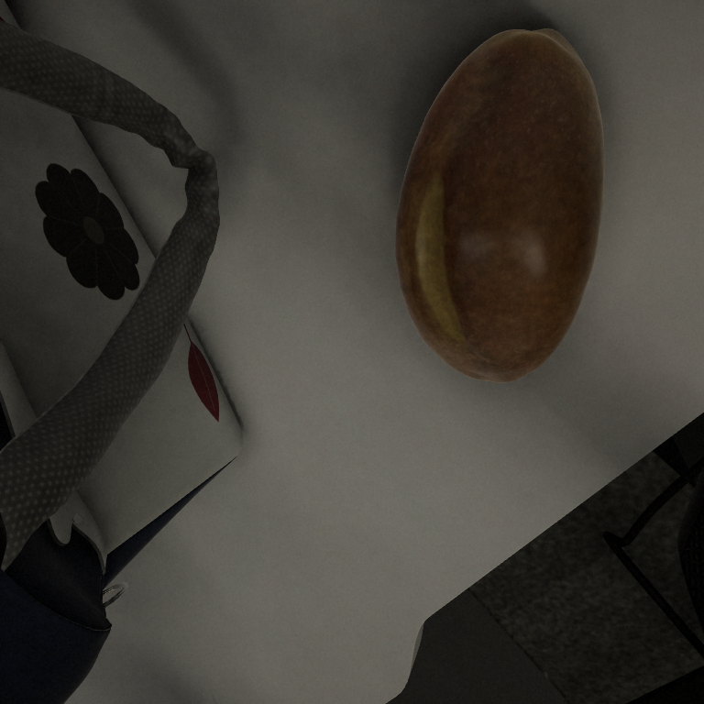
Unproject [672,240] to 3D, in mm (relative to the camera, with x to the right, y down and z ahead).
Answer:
(110, -38, 264)

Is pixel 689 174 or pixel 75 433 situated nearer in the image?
pixel 75 433

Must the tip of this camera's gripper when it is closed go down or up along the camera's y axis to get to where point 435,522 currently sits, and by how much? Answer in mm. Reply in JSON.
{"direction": "down", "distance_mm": 60}

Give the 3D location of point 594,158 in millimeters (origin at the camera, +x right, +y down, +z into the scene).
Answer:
(70, -56, 221)

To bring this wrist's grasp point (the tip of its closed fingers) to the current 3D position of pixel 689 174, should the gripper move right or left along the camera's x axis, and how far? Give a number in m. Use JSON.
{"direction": "right", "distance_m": 0.113}

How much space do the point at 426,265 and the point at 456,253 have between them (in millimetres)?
12

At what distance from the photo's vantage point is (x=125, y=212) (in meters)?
0.327

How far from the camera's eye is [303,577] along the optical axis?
1.303 ft

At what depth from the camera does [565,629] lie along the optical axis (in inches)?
49.53

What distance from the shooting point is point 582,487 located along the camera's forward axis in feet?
1.046

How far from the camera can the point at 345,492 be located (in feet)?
1.191

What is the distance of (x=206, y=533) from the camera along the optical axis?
40.7 cm

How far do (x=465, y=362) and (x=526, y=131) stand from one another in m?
0.081

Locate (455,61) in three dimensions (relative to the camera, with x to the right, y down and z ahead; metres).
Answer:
(0.035, -0.099, 0.263)

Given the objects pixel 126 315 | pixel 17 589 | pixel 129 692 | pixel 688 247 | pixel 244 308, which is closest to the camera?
pixel 17 589

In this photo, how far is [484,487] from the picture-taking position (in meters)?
0.335

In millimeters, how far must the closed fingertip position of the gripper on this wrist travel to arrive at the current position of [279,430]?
253

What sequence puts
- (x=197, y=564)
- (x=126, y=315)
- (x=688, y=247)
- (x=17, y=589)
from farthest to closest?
1. (x=197, y=564)
2. (x=688, y=247)
3. (x=126, y=315)
4. (x=17, y=589)

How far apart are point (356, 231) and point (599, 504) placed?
3.106 feet

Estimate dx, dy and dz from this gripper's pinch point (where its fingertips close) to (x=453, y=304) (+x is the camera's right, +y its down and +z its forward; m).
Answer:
(0.032, -0.032, 0.126)

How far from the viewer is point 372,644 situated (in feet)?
1.319

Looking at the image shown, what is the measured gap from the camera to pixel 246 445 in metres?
0.371

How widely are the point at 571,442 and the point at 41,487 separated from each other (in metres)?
0.205

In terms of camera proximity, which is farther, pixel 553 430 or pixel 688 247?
pixel 553 430

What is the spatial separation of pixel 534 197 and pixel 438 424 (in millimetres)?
137

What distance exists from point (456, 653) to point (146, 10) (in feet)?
3.553
